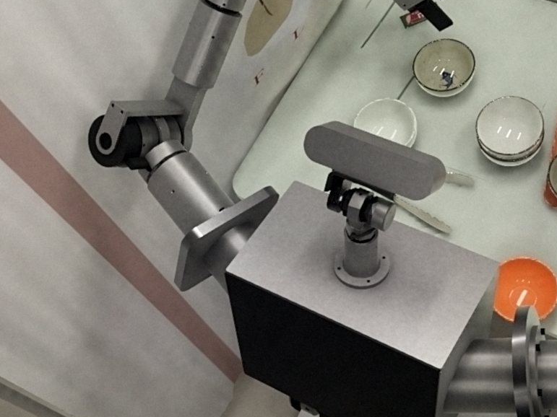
The beige grey bowl at x=457, y=61 has a width of 0.12 m.
A string stretched from the brown-rimmed white bowl at x=498, y=127 to the beige grey bowl at x=457, y=61 would measure 0.17 m.
The real width of the brown-rimmed white bowl at x=498, y=127 is roughly 0.12 m.
